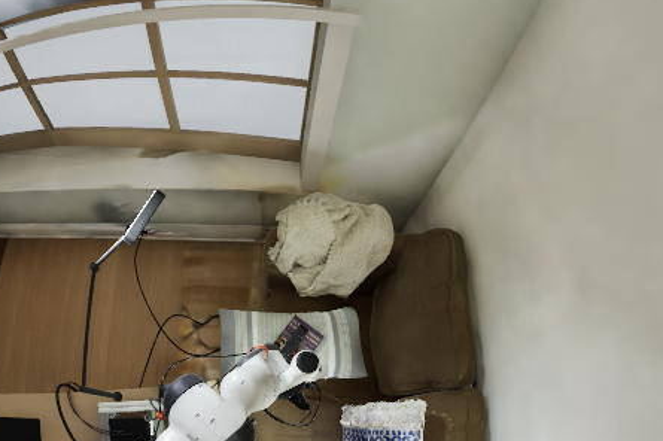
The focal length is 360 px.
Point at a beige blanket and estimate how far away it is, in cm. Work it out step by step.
Location: (352, 248)
Endpoints: (277, 236), (384, 260)
Size in pixels = √((384 − 277)² + (260 − 236)²) = 110 px
Actual size ≈ 48.7 cm
Depth = focal length × actual size / size in pixels = 360 × 48.7 / 110 = 159.4 cm
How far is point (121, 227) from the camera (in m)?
2.196
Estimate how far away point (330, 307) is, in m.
1.763
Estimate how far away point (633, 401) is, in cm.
54.8
